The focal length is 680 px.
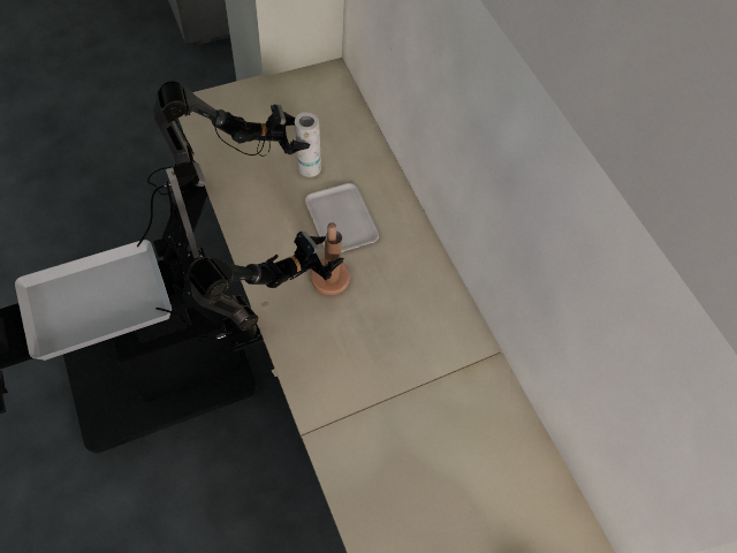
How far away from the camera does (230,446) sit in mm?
2701

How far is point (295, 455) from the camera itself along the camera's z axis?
2.699 m

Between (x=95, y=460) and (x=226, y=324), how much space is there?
3.520 feet

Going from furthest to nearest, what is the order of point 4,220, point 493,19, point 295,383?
point 4,220, point 295,383, point 493,19

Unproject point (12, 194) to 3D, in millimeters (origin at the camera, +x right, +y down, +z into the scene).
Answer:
(-1690, -390, 3210)

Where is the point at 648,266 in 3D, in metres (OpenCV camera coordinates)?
(0.557, -0.019, 1.344)

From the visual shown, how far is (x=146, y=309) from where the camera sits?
2175mm

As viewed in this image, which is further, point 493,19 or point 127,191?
point 127,191

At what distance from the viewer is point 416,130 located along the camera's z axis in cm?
223.5

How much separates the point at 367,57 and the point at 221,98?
589mm

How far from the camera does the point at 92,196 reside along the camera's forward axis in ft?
10.605

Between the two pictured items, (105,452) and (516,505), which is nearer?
(516,505)

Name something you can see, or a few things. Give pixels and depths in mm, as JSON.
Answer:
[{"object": "white tray", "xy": [357, 234], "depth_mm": 2332}, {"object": "white paper towel roll", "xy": [310, 169], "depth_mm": 2404}]

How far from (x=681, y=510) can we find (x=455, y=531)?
61.5 centimetres

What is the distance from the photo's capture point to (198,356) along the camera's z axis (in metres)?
2.525

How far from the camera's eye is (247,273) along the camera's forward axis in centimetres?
181.1

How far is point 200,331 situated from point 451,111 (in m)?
1.159

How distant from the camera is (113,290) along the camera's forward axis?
2198 mm
